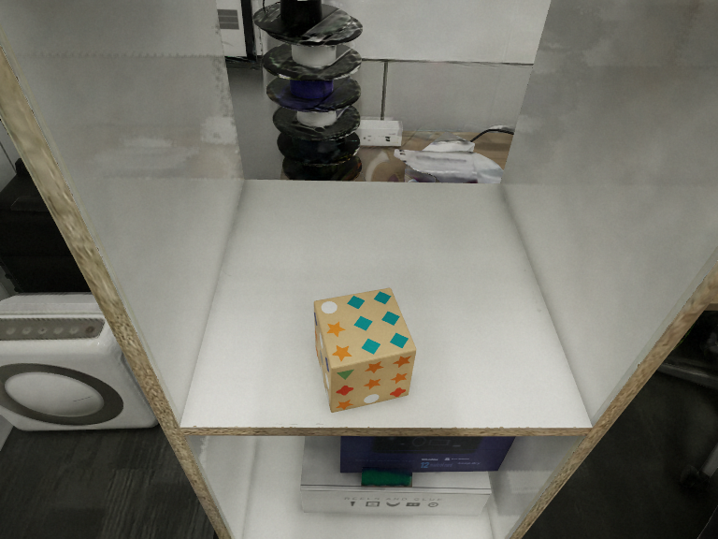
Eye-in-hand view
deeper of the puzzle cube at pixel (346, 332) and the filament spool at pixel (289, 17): The filament spool
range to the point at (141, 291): 0.270 meters
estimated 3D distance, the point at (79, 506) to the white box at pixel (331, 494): 1.134 meters
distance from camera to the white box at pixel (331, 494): 0.543 meters
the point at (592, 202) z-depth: 0.349 meters
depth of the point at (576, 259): 0.371 meters
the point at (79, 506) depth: 1.327 meters
